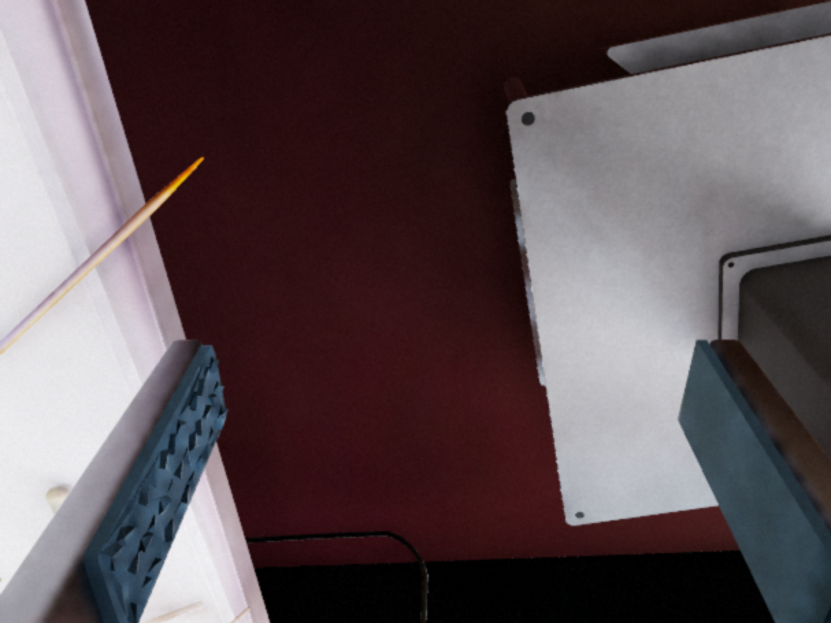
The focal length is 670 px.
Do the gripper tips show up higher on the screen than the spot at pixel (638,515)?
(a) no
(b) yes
(b)
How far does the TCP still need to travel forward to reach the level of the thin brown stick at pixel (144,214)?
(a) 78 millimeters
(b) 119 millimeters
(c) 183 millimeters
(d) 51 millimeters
(a)
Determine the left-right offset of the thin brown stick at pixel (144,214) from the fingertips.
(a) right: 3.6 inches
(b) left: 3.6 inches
(b)
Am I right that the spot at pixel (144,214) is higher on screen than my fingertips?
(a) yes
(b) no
(a)
